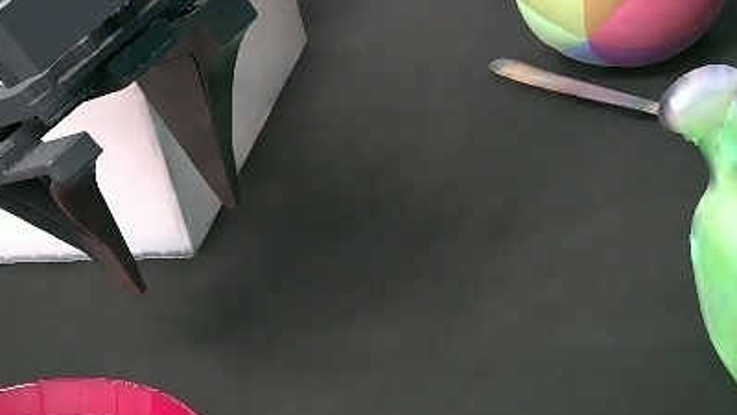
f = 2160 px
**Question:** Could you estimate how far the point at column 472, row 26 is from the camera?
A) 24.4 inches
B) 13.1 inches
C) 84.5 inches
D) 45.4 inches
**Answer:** D

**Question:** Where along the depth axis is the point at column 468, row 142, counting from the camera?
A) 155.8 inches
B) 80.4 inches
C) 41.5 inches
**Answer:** C

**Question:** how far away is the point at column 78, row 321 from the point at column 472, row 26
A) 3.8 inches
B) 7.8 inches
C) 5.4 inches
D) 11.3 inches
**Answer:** D

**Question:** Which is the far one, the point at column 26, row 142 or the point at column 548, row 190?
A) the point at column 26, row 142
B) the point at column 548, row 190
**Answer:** B

